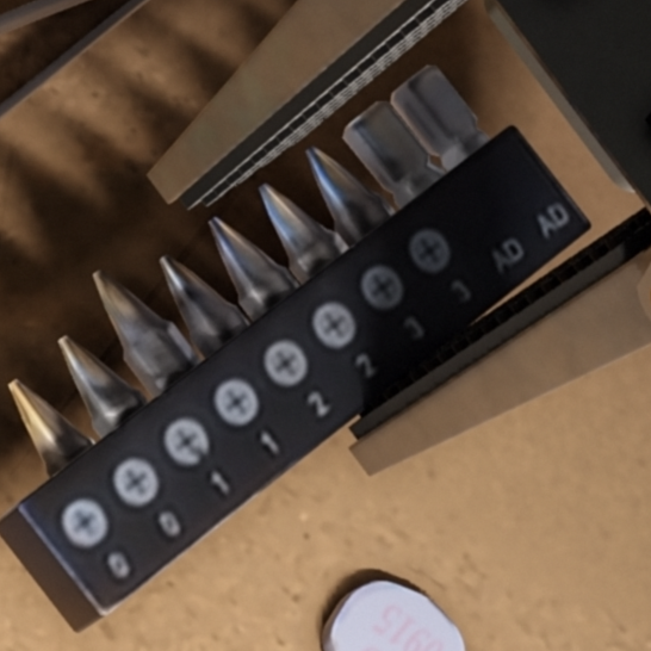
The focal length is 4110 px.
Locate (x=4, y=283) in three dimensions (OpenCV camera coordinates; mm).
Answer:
(-41, -5, 518)

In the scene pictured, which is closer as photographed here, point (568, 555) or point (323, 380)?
point (323, 380)

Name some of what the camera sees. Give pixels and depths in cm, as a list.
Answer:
- labelled black bit strip (131, 475): 48.2 cm

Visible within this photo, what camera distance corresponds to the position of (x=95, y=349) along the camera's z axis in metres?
0.52

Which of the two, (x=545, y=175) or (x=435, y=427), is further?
(x=545, y=175)

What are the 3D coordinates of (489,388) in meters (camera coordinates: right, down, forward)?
(0.019, 0.007, 0.470)

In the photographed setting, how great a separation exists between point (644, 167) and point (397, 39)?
0.334 ft

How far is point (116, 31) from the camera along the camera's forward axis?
53.5 centimetres

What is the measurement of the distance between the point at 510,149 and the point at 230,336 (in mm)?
47

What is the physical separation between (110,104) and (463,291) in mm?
57

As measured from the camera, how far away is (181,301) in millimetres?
496

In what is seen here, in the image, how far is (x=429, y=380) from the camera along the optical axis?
1.578 ft

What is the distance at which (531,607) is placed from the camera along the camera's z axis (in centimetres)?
53.4

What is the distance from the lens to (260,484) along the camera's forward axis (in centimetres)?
48.8

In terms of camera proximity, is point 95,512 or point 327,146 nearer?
point 95,512

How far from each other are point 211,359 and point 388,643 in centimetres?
5.1

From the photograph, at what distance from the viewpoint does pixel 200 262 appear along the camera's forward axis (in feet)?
1.74

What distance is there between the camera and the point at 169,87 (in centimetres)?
53.5
